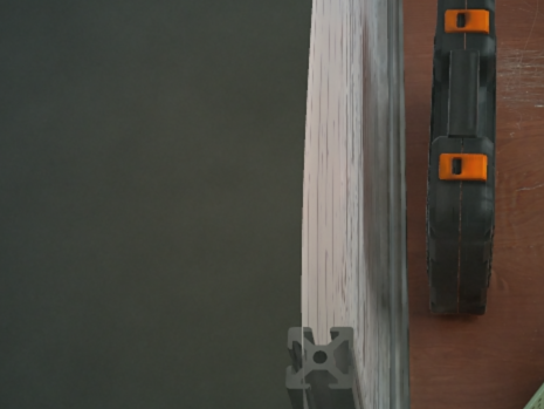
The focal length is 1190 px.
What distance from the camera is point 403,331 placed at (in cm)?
166.2

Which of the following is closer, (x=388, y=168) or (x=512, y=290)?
(x=512, y=290)

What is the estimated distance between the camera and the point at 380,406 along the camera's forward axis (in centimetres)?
158.9

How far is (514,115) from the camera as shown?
1.801 meters

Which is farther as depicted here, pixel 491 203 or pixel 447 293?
pixel 447 293

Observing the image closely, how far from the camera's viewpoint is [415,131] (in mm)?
1809

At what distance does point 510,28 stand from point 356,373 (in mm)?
1343

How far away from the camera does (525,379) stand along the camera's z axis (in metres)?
1.583

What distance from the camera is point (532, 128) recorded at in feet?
5.857

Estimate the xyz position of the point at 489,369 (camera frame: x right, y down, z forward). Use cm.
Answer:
(29.3, 22.2, 159.6)

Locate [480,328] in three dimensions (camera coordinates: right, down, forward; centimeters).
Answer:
(28.6, 17.0, 162.9)

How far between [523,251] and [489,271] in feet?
0.484

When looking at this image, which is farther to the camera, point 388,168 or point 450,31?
point 388,168

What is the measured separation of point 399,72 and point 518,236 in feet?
1.158

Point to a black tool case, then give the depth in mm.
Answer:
(456, 97), 1491 mm

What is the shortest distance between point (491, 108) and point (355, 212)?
324 millimetres

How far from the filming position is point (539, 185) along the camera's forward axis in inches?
68.22

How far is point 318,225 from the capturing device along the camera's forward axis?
30.32 inches
